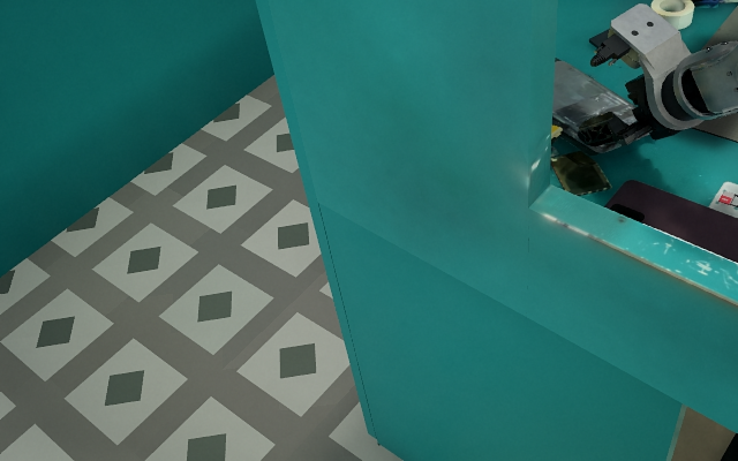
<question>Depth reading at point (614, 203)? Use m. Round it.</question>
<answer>I'd estimate 0.76 meters.</answer>
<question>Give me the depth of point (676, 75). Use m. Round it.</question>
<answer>0.68 meters from the camera.</answer>
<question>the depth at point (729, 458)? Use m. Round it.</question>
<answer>Looks like 1.28 meters.</answer>
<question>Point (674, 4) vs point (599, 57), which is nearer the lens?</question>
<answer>That's point (599, 57).</answer>
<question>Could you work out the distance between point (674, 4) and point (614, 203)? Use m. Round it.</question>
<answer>Just about 0.38 meters.</answer>
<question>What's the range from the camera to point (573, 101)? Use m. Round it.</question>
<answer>About 0.86 meters.</answer>
